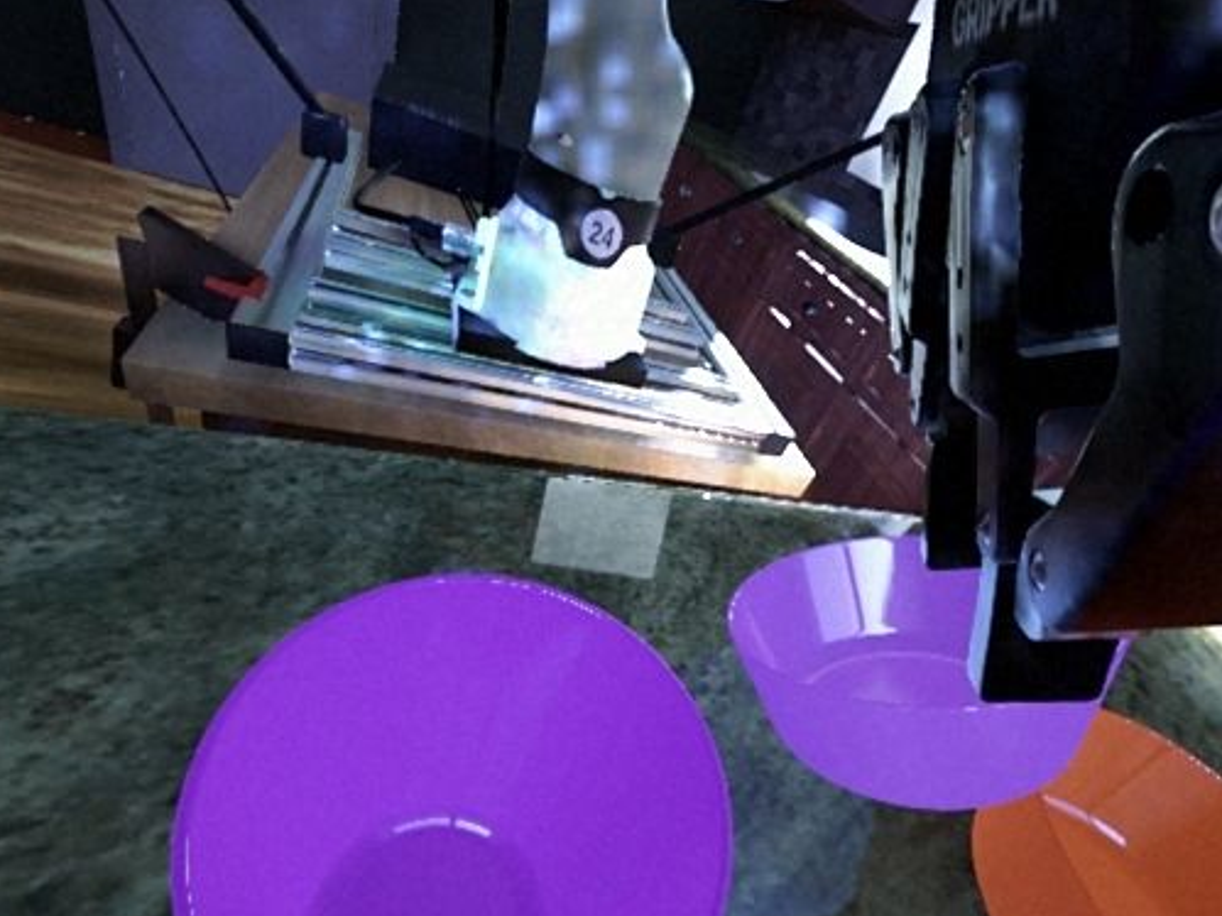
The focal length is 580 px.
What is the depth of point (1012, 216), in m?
0.074
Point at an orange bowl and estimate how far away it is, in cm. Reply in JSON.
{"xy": [1186, 882], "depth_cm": 21.8}
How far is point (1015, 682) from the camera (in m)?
0.113
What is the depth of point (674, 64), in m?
0.402
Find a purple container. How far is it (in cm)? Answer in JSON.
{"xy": [468, 782], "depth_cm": 14.9}
